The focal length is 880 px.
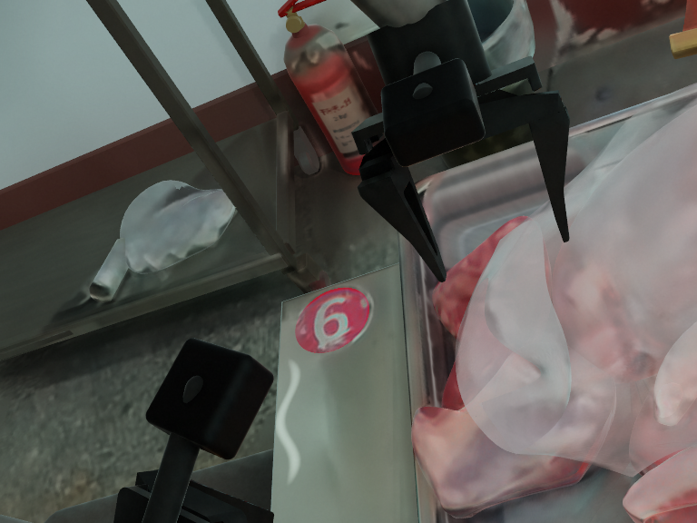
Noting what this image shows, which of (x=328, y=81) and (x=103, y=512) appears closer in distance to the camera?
(x=103, y=512)

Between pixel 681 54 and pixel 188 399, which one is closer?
pixel 188 399

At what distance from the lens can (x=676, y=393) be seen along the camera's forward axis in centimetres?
53.8

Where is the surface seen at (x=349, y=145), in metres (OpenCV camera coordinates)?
(0.002, -0.211, 1.604)

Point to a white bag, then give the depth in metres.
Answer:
(158, 237), 1.490 metres

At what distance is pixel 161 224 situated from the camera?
150.1cm

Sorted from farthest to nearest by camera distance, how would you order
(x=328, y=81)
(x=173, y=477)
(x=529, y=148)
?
(x=328, y=81), (x=529, y=148), (x=173, y=477)

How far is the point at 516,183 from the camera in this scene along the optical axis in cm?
78.5

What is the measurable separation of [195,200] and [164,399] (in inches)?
45.35

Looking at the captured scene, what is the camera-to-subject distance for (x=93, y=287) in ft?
4.836

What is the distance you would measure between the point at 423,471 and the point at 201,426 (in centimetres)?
27.1

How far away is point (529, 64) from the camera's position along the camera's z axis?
453 millimetres

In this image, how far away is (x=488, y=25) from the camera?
1.479m

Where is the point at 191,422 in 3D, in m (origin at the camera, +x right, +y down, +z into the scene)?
(-0.065, 0.067, 0.362)

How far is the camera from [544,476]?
22.25 inches

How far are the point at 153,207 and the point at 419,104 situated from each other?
120.9 cm

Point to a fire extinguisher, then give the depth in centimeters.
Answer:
[315, 79], 150.2 centimeters

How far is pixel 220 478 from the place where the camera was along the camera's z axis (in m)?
1.047

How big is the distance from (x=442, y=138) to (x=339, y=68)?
115.3 cm
